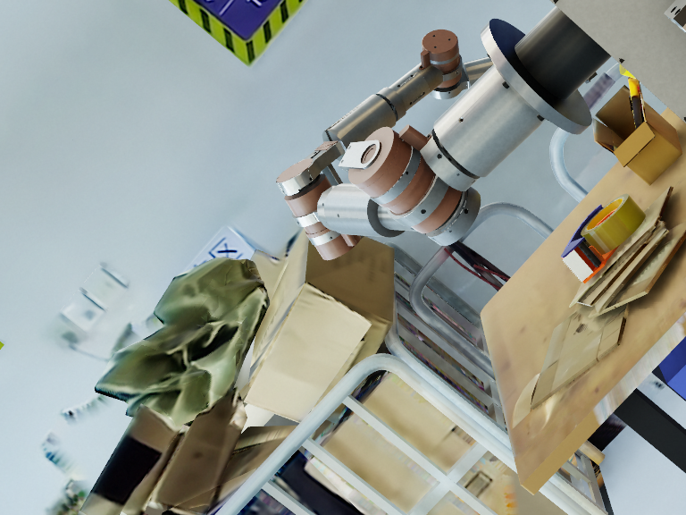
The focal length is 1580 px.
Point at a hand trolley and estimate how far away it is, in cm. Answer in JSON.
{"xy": [575, 191], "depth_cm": 356.9}
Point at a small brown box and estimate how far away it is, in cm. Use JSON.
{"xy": [661, 139], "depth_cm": 268.1}
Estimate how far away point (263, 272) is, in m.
3.88
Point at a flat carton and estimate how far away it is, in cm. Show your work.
Location: (648, 226)
Edges: (582, 296), (670, 195)
Size in the image = √((670 − 582)² + (296 − 195)²) = 134 px
Physical size ≈ 21.7 cm
Depth = focal length × physical size / size in the image = 1580 × 21.7 / 134 = 255.9 cm
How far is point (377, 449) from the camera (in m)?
3.62
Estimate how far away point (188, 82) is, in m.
4.13
